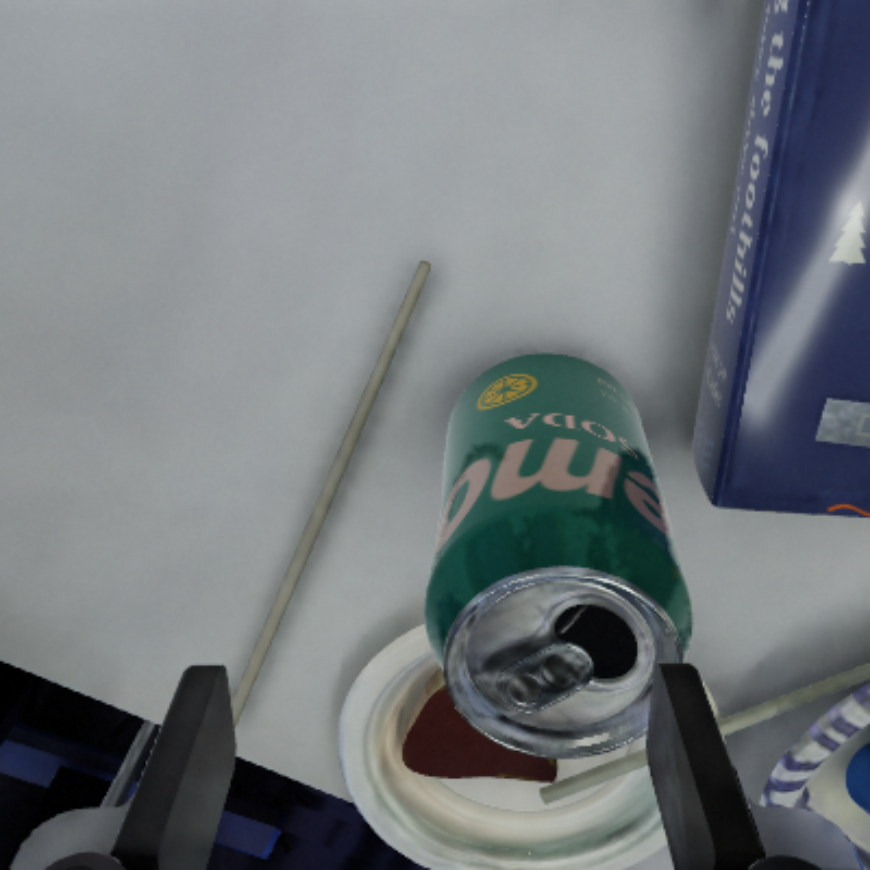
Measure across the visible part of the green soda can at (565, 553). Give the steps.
Real size ≈ 6.2 cm
Opposite edges: (426, 590), (672, 525)
Apparent size = √((672 − 426)² + (590 − 525)²) = 254 px
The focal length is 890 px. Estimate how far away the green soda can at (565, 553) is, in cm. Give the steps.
Depth = focal length × real size ÷ apparent size = 890 × 6.2 ÷ 254 = 21.7 cm
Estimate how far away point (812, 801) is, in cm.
36.8
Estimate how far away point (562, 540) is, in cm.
19.4
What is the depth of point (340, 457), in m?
0.310
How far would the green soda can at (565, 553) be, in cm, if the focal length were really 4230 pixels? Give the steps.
Depth = focal length × real size ÷ apparent size = 4230 × 6.2 ÷ 254 = 103.3 cm
